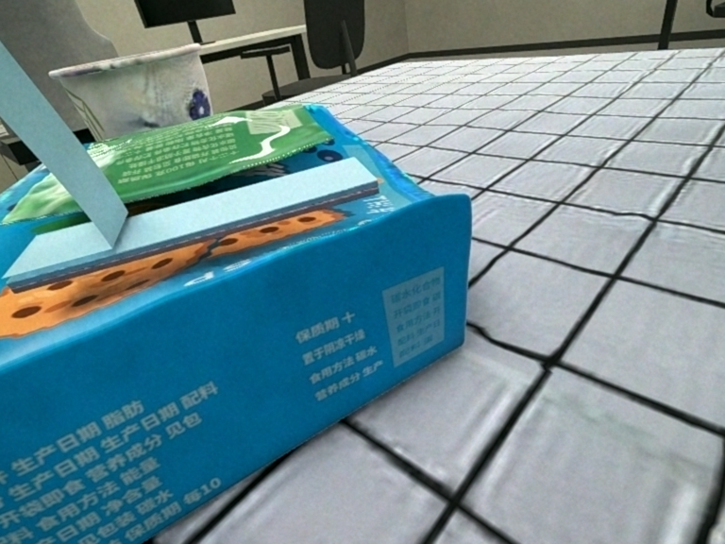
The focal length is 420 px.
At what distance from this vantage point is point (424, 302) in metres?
0.102

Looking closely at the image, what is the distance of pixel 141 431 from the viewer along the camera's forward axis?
0.267ft

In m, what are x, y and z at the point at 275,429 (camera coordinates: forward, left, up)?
(0.096, 0.020, -0.036)

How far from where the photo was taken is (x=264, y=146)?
129 mm

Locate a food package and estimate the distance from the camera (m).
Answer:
(259, 133), 0.137 m

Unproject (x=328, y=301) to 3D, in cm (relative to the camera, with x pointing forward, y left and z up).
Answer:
(8.9, 0.7, -0.6)

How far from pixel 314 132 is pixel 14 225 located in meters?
0.098

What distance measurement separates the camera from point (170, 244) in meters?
0.087

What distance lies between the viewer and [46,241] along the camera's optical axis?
93 mm

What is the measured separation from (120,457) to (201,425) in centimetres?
1.5

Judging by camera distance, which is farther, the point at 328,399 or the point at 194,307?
the point at 328,399

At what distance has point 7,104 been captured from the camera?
0.072 m

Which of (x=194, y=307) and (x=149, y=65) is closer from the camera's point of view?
(x=194, y=307)

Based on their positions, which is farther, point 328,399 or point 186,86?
point 186,86

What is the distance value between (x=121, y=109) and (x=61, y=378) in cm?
16.7

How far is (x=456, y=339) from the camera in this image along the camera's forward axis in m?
0.117

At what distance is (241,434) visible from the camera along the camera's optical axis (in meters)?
0.092

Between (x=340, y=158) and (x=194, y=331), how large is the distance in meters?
0.136
